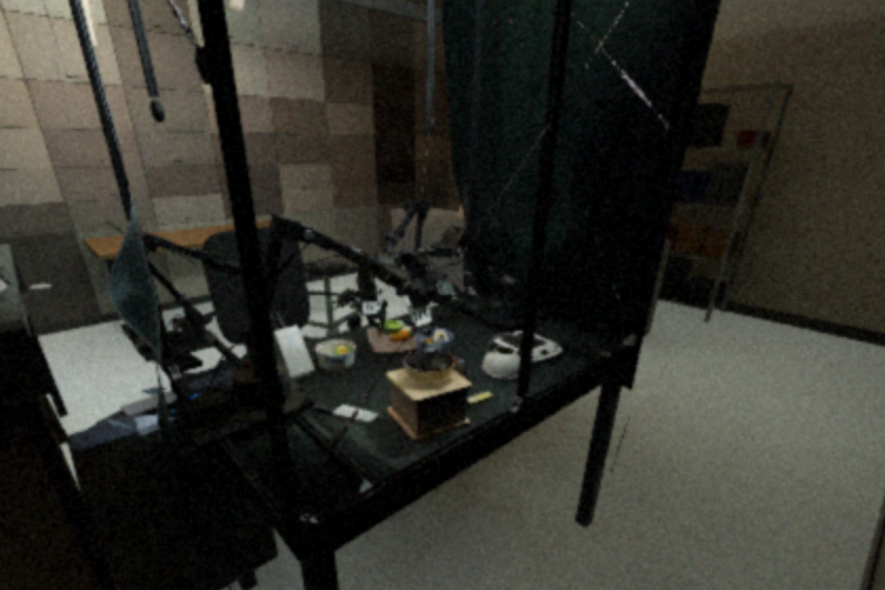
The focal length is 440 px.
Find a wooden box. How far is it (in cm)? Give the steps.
Pixel: (437, 414)
Opposite edges: (392, 404), (465, 407)
Apparent size = √((465 - 392)² + (407 - 404)²) = 73 px
True size ≈ 17.5 cm
Depth = focal length · true size / apparent size = 440 · 17.5 / 73 = 105.5 cm
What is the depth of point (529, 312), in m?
0.981
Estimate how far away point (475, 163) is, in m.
1.740
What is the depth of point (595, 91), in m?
1.343
